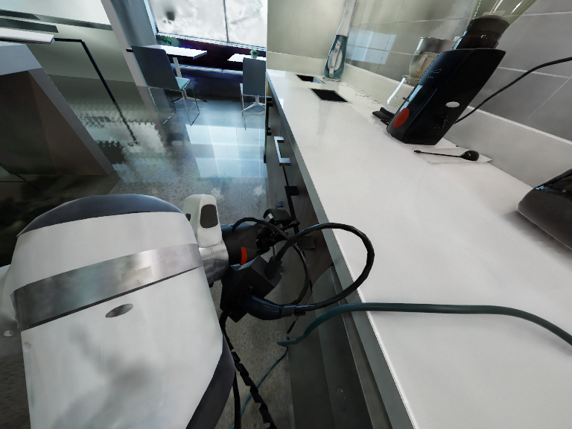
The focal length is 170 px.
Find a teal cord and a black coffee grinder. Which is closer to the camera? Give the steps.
Teal cord: at (568, 339), depth ≈ 17.4 cm
Black coffee grinder: at (451, 70), depth ≈ 42.4 cm
Comparison: 17.4 < 42.4
Answer: teal cord
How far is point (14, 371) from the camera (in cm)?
69.8
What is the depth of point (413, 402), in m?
0.143
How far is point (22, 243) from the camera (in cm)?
8.9
